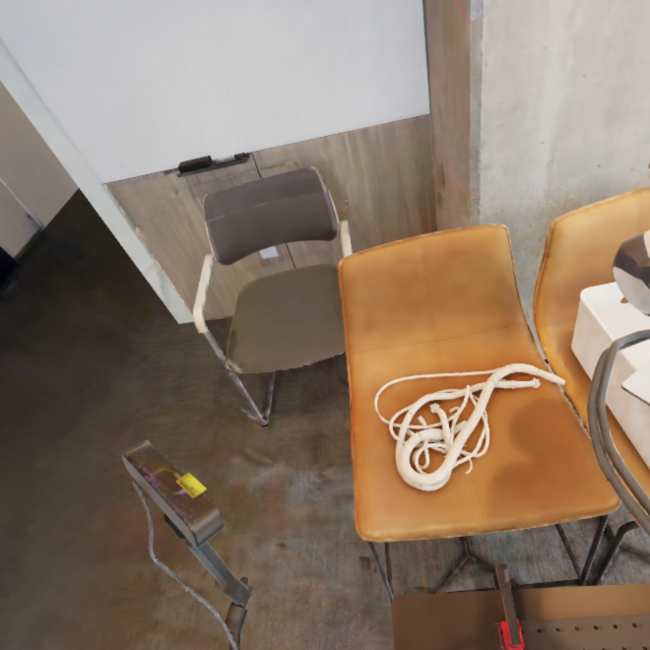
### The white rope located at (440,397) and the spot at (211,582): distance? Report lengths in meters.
That's roughly 1.12 meters.

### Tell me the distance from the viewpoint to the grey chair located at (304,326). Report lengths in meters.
Roughly 1.53 meters from the viewpoint.

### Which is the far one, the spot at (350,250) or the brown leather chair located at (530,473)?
My answer is the spot at (350,250).

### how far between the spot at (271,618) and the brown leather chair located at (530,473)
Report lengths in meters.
1.04 meters or so.

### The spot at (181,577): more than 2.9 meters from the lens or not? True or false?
false

